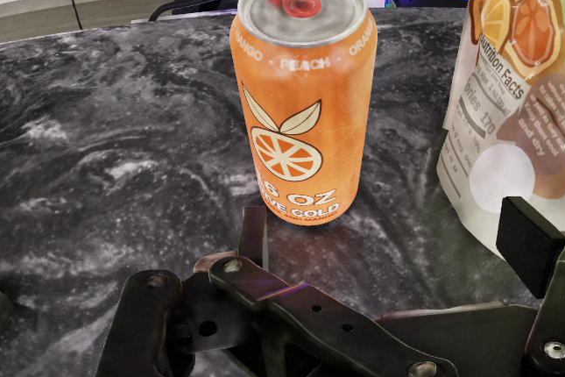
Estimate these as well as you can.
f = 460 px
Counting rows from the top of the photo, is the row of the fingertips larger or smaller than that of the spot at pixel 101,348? smaller
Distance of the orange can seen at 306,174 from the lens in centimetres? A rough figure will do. 24 centimetres
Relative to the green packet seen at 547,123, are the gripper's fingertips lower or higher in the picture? lower
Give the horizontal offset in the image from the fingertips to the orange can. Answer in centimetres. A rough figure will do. 3 centimetres to the left
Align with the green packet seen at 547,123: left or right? right
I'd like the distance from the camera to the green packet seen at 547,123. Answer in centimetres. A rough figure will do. 21 centimetres
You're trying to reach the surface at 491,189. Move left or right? right
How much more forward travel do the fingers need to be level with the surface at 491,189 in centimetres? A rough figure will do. 7 centimetres
